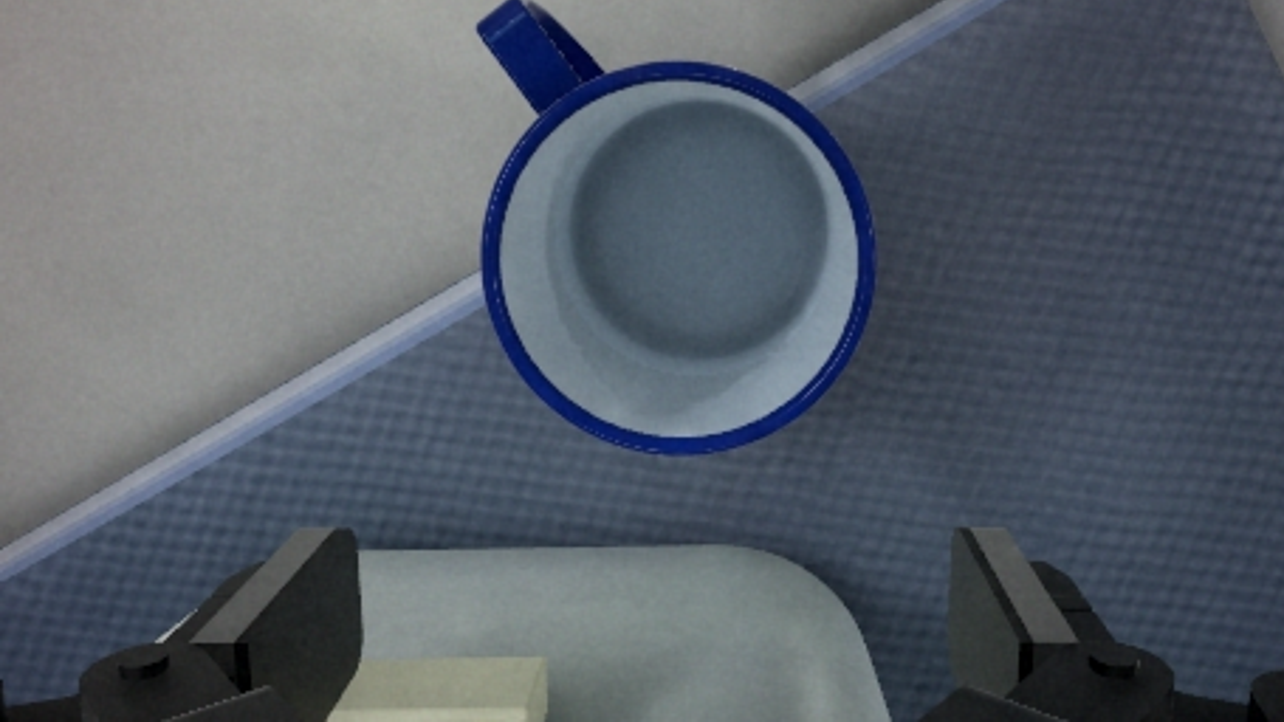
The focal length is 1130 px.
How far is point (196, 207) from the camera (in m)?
0.316
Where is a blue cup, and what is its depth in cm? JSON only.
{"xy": [627, 280], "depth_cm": 29.4}
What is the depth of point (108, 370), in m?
0.325
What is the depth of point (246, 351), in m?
0.323
